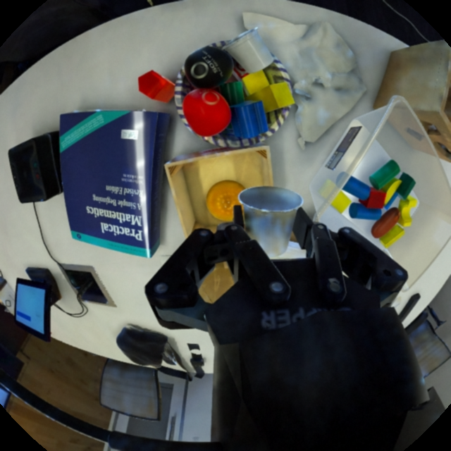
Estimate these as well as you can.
**Question:** Does the white cylinder seen at (250, 53) lie left or right of the jaws?
**Answer:** left

**Question:** How far is it, along the gripper's heading, from the fingertips to the white cylinder seen at (250, 53) in m? Just the number.
**Answer:** 0.073

